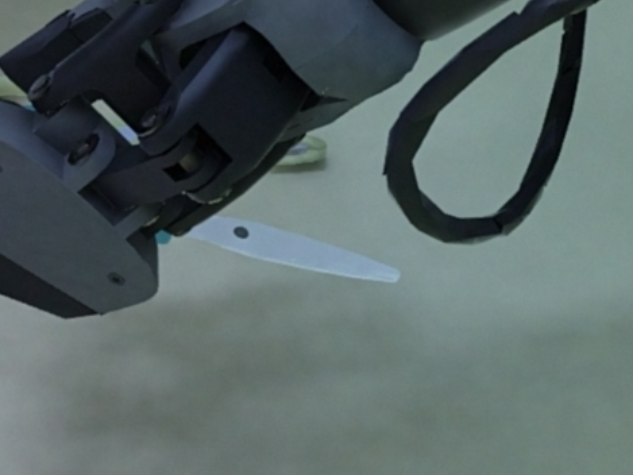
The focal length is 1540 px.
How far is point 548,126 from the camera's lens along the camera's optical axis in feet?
1.195

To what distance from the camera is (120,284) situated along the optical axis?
0.355 metres

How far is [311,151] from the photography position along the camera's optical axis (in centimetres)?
54.6

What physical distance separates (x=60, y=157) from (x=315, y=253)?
0.314ft

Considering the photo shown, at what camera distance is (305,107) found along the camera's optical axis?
338 mm

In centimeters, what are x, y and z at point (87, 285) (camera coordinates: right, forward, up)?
(-5.4, 36.0, -1.1)

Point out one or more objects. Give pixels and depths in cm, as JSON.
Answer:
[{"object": "teal scissors", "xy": [305, 255], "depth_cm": 41.1}]

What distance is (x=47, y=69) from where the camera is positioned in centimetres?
40.6

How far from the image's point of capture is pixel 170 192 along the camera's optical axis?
1.069 feet

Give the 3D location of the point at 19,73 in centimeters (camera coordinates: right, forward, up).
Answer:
(-8.0, 41.2, 4.4)

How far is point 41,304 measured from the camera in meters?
0.372

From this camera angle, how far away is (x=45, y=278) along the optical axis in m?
0.364
